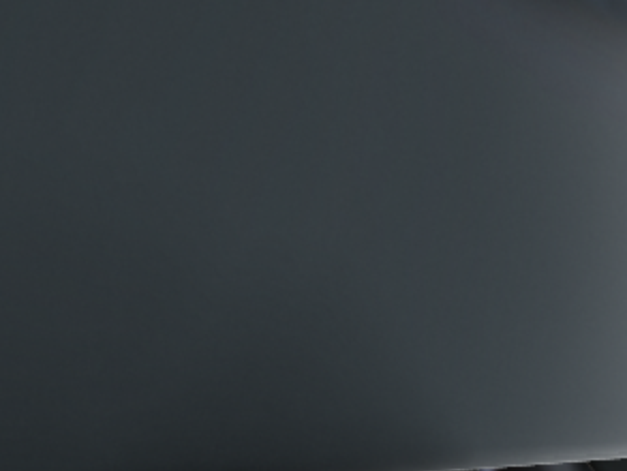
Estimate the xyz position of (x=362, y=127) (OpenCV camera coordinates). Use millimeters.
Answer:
(6, -13, 68)

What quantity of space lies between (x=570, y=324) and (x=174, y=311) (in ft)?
0.197

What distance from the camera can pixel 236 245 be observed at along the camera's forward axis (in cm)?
6.1

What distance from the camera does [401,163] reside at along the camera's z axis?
0.230ft

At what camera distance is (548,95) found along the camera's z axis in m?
0.080

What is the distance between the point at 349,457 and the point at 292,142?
0.040 m

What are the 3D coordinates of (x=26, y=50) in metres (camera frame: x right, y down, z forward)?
(-0.028, -0.017, 0.054)

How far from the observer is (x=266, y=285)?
2.46 inches

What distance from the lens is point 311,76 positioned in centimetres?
6.6

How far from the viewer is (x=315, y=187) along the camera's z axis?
0.065m

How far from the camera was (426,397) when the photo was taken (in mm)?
71

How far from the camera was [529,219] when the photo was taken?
0.257 ft

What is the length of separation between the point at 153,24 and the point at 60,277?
28 mm

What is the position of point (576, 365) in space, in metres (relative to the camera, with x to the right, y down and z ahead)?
(0.041, 0.021, 0.082)

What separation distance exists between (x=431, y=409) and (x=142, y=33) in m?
0.058

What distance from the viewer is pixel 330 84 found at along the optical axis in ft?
0.219
